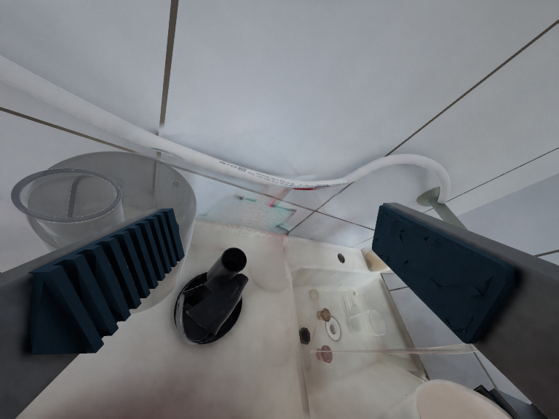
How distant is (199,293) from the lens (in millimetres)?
241

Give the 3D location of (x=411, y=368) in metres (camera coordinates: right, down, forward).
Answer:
(0.413, 0.497, 0.509)

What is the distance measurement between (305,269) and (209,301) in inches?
11.86

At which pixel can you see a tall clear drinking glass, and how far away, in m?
(372, 317), 0.544 m

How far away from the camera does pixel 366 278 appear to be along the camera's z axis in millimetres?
622

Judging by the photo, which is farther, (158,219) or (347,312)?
(347,312)

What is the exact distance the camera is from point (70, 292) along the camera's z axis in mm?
35

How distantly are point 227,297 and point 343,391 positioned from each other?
0.426m

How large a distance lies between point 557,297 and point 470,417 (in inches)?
11.92

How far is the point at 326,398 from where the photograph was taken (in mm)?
367

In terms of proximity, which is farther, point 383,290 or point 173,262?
point 383,290

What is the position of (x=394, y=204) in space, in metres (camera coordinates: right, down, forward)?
(0.048, -0.002, 0.068)

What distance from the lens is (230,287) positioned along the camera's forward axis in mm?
229

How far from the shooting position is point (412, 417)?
379mm

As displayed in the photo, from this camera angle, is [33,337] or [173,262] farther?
[173,262]

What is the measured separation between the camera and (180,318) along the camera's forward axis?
0.692 ft

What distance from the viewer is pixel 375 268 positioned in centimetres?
58.3

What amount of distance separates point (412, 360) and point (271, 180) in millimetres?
732

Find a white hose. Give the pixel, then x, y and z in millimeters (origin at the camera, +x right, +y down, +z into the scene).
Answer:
(53, 96), at (-162, -81, 117)
